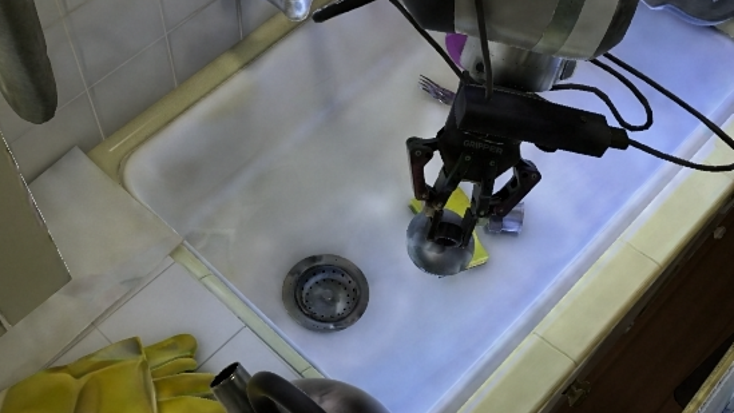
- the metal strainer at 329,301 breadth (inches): 3
